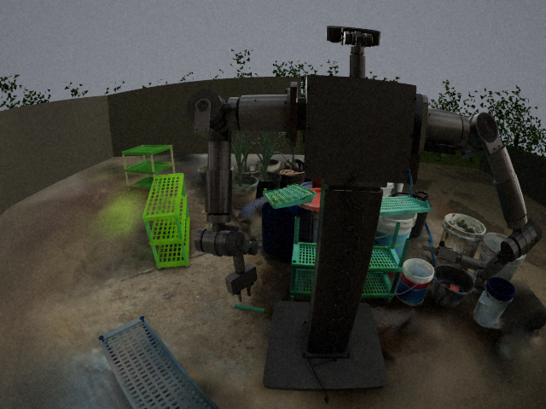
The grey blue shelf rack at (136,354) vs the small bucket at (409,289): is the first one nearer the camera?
yes
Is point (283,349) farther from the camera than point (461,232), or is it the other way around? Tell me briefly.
Point (461,232).
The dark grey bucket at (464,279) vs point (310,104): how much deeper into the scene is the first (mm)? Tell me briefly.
Roughly 591mm.
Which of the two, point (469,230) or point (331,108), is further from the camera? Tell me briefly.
It's point (469,230).
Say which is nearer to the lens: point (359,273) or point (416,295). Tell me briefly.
The nearer one is point (359,273).
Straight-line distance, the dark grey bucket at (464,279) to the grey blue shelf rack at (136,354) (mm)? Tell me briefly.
Roughly 1623mm.
